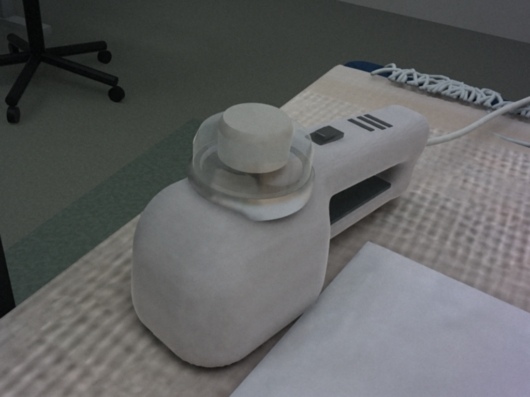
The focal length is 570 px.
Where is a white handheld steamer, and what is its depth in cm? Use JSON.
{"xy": [197, 287], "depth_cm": 24.7}
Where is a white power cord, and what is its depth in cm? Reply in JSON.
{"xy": [456, 135], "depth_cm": 44.6}
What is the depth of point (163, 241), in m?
0.255
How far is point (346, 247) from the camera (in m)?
0.365
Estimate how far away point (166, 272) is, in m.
0.255
